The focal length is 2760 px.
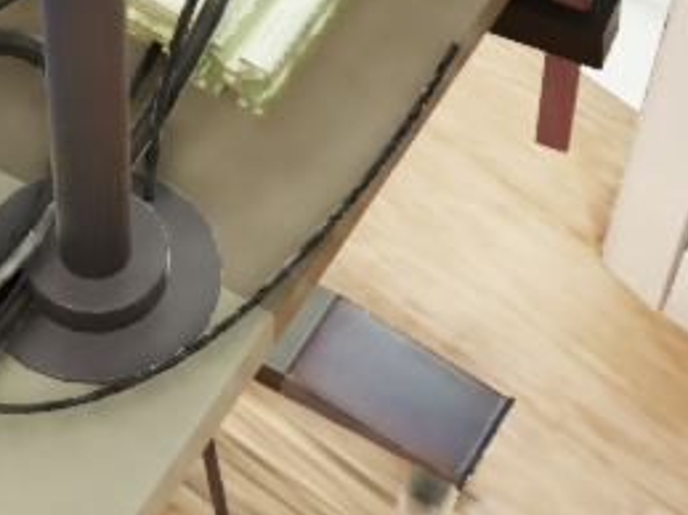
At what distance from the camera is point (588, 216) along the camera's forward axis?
80.08 inches

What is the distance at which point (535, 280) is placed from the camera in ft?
6.57

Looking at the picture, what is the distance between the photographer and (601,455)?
1.94 metres

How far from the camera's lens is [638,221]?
1936 millimetres

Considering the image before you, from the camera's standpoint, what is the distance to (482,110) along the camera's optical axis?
2.08 meters

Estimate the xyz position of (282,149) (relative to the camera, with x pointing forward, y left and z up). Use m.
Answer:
(1.177, 0.026, 0.046)

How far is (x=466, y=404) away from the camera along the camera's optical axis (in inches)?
71.27

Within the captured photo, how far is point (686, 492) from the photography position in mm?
1926

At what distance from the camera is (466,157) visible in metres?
2.05

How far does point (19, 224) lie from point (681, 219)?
2.712 feet

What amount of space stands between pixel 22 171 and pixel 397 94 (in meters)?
0.16

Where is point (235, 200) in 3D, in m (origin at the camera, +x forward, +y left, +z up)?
(1.163, 0.046, 0.024)

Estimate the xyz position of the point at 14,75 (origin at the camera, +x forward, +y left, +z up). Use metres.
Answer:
(1.188, 0.141, 0.078)

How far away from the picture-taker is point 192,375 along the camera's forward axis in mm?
1120
